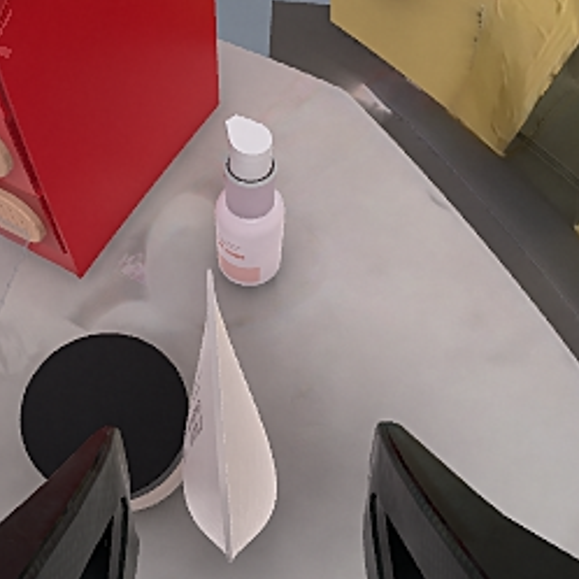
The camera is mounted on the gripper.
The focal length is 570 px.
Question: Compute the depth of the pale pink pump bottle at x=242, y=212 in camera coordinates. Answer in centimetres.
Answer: 28.5 centimetres, roughly.

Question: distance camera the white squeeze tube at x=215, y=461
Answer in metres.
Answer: The camera is 0.135 metres from the white squeeze tube at x=215, y=461.

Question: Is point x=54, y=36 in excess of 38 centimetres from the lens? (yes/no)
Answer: No

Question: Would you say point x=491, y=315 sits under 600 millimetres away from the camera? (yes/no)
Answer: Yes

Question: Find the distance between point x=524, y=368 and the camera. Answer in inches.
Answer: I'd say 12.8 inches.

